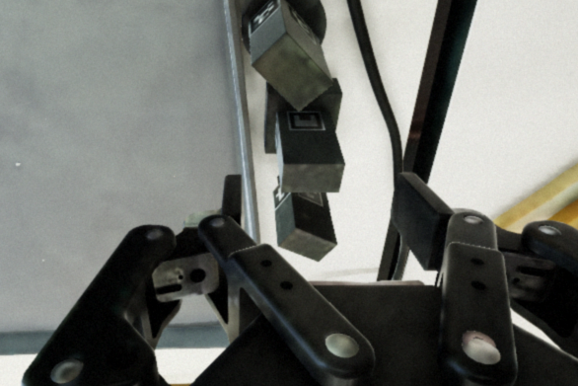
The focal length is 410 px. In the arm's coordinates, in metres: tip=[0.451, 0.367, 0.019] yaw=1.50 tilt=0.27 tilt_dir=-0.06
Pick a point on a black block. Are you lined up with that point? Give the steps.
Black block: pixel (280, 54)
Where the gripper would land: (297, 98)
Gap right in the image ≈ -0.014 m
Gap up in the image ≈ 0.046 m
Image right, in the arm's axes = (cos(yaw), sin(yaw)) = (cos(1.50), sin(1.50)) = (0.071, 0.997)
Image up, in the arm's axes = (-sin(yaw), cos(yaw)) = (-0.997, 0.071)
Move = gap right * image right + gap up * image up = -0.014 * (0.071, 0.997) + 0.046 * (-0.997, 0.071) = (-0.047, -0.011) m
Goal = tip + move = (0.451, 0.367) + (-0.047, -0.011) = (0.404, 0.356) m
Length of the move = sqrt((-0.047)^2 + (-0.011)^2) = 0.048 m
Lined up (within 0.02 m)? 0.048 >= 0.02, so no
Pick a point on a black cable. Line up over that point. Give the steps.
Black cable: pixel (397, 151)
Where the gripper would land: (297, 98)
Gap right in the image ≈ 0.070 m
Gap up in the image ≈ -0.046 m
Image right, in the arm's axes = (cos(yaw), sin(yaw)) = (cos(1.50), sin(1.50)) = (0.071, 0.997)
Image up, in the arm's axes = (-sin(yaw), cos(yaw)) = (-0.997, 0.071)
Move = gap right * image right + gap up * image up = 0.070 * (0.071, 0.997) + (-0.046) * (-0.997, 0.071) = (0.051, 0.067) m
Goal = tip + move = (0.451, 0.367) + (0.051, 0.067) = (0.502, 0.434) m
Length of the move = sqrt(0.051^2 + 0.067^2) = 0.084 m
Lined up before moving (within 0.02 m)? 0.084 >= 0.02, so no
